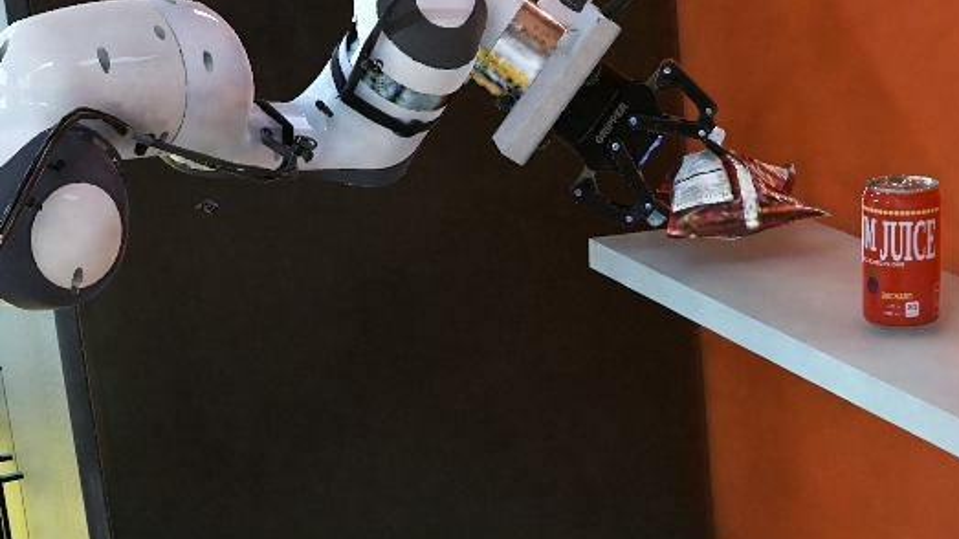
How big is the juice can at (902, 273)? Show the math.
Real span ≈ 11.5 cm
Opposite edges: (902, 176), (902, 331)
Apparent span = 331 - 176 = 155 px
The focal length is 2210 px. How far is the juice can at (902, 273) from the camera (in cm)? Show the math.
Distance = focal length · real span / apparent span = 2210 · 11.5 / 155 = 164.0 cm
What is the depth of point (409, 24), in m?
1.67
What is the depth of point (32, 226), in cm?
137.0
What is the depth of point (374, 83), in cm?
169.1
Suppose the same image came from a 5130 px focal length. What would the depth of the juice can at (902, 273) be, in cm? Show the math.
Distance = focal length · real span / apparent span = 5130 · 11.5 / 155 = 380.6 cm
